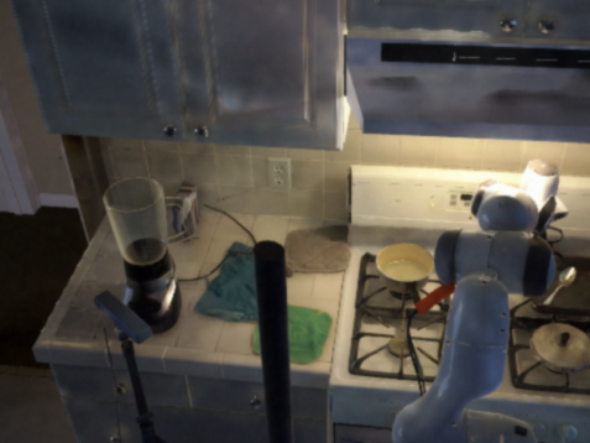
**From where this photo was taken, how far away is the surface at x=567, y=401?**
~1.69 metres

**Is the silver pot lid near x=569, y=352 less than 0.9 metres from the camera? Return a boolean.**
false

**The surface at x=160, y=171 or the drawer near x=95, y=382: which one is nearer the camera?**
the drawer near x=95, y=382

